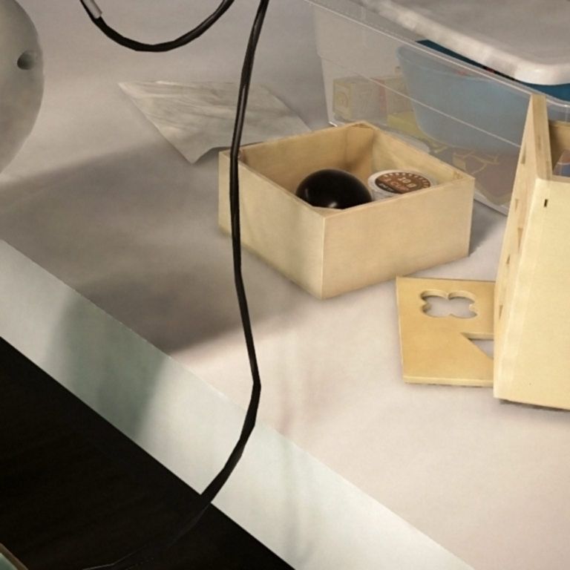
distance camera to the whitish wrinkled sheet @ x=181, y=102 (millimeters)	1276
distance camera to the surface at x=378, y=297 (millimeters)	964
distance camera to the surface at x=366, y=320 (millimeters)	935
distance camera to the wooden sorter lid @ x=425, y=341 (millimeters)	899
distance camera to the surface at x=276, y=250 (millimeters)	989
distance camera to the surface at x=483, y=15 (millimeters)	1149
